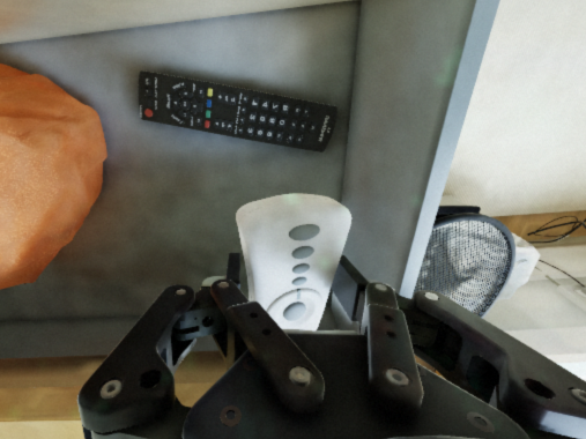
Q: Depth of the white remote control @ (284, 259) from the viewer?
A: Roughly 14 cm
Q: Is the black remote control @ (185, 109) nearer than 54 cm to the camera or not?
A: Yes
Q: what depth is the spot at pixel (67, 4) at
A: Roughly 15 cm
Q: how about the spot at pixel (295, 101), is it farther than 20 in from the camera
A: No
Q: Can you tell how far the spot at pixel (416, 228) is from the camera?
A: Roughly 21 cm
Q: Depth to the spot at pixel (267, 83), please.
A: Roughly 28 cm
